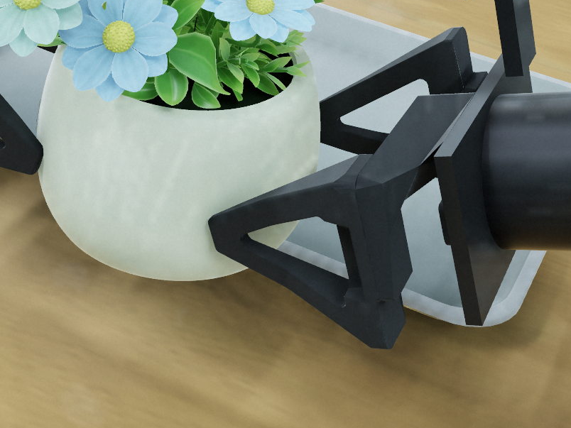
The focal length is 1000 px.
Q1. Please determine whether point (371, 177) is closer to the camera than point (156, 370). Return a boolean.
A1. True

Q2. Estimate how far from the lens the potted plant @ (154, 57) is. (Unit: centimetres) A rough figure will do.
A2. About 31 centimetres

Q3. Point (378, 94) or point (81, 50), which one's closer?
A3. Point (81, 50)

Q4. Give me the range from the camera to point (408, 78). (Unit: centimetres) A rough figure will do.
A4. About 42 centimetres

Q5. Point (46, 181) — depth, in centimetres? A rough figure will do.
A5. About 40 centimetres

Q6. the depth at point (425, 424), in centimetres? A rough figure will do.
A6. About 44 centimetres

